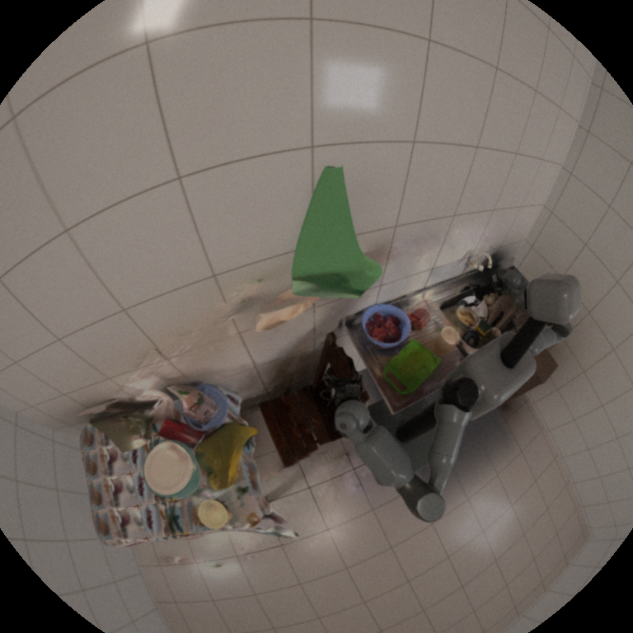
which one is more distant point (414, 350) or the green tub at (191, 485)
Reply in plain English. Ranking point (414, 350) and the green tub at (191, 485) by depth, the farther comes out as point (414, 350).
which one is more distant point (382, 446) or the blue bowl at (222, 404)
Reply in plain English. Ranking point (382, 446) and the blue bowl at (222, 404) by depth, the farther comes out as the blue bowl at (222, 404).
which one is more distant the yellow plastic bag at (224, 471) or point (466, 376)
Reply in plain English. Ranking the yellow plastic bag at (224, 471) and point (466, 376) by depth, the farther comes out as the yellow plastic bag at (224, 471).
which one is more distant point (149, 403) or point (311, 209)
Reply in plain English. Ranking point (149, 403) and point (311, 209) by depth, the farther comes out as point (149, 403).
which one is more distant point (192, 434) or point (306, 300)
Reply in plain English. Ranking point (192, 434) and point (306, 300) by depth, the farther comes out as point (192, 434).
